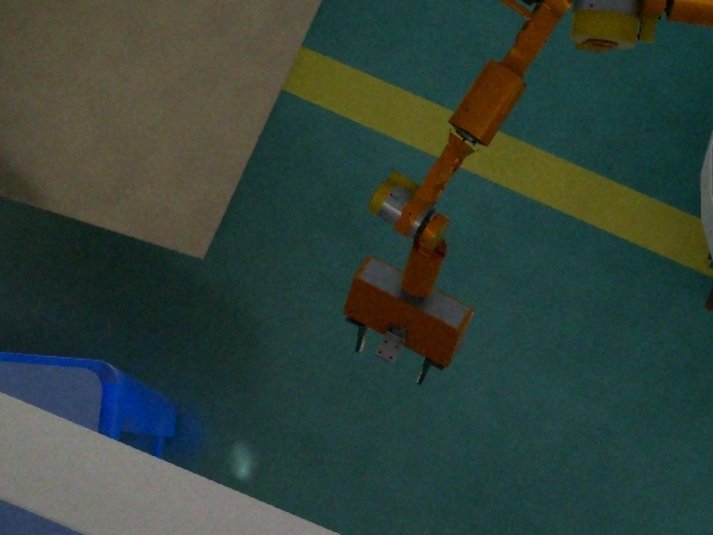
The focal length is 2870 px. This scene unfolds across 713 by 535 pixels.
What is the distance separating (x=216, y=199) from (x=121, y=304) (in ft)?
0.715

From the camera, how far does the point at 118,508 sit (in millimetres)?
2399

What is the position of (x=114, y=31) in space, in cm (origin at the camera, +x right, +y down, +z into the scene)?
(-38.0, -37.0, 449.5)

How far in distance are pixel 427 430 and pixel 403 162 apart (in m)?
0.422

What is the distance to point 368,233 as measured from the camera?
14.497 ft

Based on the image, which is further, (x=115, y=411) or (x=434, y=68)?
(x=434, y=68)

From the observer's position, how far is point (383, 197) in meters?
3.577

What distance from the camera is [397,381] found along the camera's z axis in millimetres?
4365

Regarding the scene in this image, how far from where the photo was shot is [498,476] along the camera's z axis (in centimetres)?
432.8

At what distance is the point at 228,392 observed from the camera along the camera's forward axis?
4.368 meters

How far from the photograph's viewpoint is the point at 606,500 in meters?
4.315

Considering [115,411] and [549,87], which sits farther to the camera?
[549,87]

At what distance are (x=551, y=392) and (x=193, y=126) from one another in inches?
27.31

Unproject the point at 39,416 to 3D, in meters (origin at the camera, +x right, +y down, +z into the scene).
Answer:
(-0.268, 0.126, 2.419)

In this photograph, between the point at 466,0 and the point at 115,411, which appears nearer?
the point at 115,411

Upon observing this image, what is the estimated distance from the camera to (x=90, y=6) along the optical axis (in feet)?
14.782

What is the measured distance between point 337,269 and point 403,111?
10.68 inches

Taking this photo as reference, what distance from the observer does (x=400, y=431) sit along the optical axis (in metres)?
4.347

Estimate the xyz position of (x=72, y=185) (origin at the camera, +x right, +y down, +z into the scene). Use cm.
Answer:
(-43.9, -12.7, 444.0)

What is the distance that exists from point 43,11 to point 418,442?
90.2 centimetres

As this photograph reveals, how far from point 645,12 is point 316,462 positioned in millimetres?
1348
